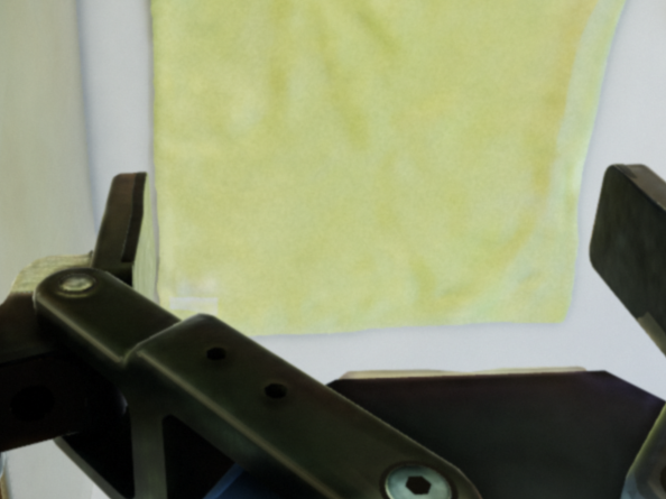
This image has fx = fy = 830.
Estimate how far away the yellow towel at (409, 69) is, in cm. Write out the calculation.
Physical size ≈ 30.0 cm
Edges: (153, 76), (606, 64)
Size in the image = √((606 − 153)² + (76 − 64)²) = 453 px
Depth = focal length × physical size ÷ size in the image = 830 × 30.0 ÷ 453 = 55.0 cm
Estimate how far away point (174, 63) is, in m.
0.55
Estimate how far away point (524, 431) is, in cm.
8.9
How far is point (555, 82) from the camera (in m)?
0.55
